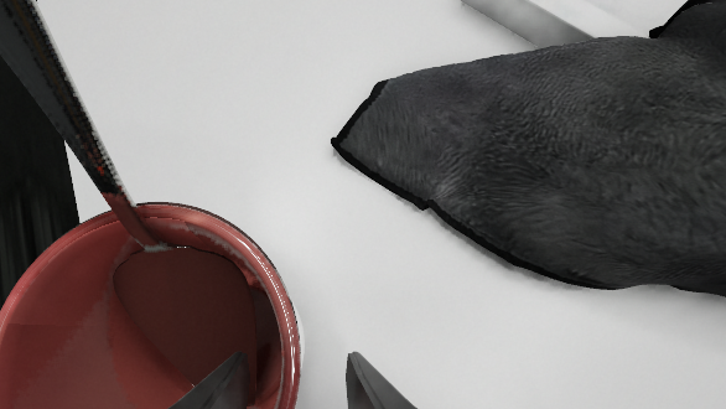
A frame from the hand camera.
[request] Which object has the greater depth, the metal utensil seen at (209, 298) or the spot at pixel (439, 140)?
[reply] spot at pixel (439, 140)
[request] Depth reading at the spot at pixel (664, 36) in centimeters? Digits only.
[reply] 22.5
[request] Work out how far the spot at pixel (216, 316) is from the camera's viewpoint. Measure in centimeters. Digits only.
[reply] 15.2
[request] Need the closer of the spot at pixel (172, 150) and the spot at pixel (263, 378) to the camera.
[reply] spot at pixel (263, 378)
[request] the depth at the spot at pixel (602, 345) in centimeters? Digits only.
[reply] 21.7
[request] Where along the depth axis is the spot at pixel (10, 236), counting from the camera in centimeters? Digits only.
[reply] 94.8
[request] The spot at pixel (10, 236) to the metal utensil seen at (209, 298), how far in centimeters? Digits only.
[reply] 116.7
